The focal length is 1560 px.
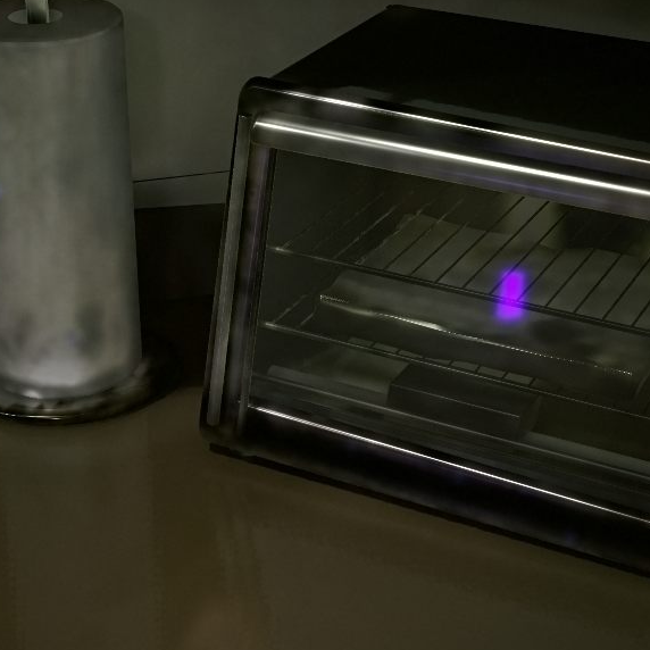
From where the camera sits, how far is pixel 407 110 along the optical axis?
1.049 meters

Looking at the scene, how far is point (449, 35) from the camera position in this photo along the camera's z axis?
120.2 centimetres

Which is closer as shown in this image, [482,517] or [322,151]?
[322,151]

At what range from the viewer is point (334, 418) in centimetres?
115.2

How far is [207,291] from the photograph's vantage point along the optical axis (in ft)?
4.727

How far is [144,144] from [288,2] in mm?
176

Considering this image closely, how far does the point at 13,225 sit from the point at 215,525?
275 millimetres

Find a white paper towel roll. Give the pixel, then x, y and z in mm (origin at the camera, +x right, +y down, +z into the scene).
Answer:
(68, 276), at (-197, -37, 1197)

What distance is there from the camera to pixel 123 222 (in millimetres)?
1215

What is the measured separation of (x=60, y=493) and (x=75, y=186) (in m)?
0.230

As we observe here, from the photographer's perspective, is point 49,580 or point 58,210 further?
point 58,210

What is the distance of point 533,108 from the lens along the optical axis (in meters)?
1.061

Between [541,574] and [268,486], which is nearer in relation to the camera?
[541,574]

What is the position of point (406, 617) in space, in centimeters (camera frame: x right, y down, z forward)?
(5.4, 19.4, 103.2)

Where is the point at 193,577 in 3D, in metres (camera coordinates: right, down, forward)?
(-0.090, 0.174, 1.069)

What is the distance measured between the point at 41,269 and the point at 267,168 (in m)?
0.211

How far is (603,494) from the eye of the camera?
107.1cm

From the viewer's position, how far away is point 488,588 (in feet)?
3.479
